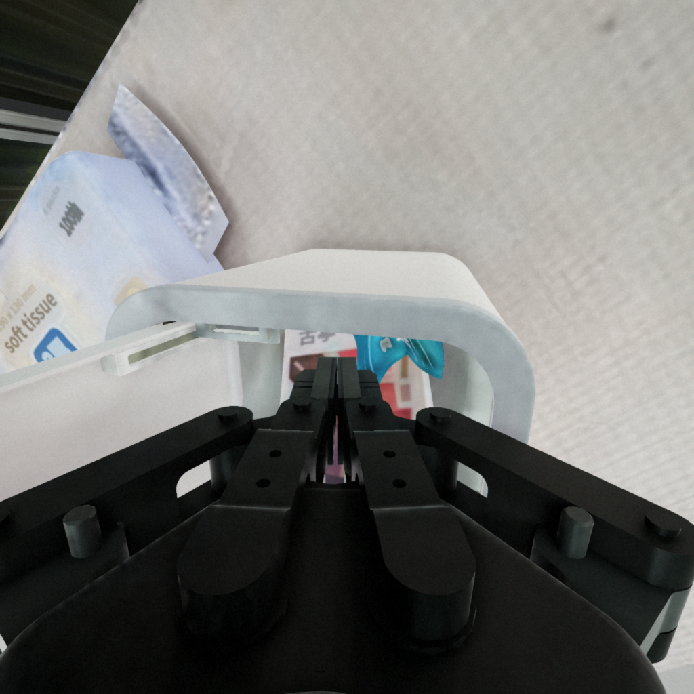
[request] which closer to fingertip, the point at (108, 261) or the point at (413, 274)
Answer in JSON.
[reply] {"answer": "point at (413, 274)"}
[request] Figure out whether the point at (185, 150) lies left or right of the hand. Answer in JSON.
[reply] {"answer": "left"}
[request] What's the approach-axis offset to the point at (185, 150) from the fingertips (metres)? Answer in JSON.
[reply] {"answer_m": 0.163}
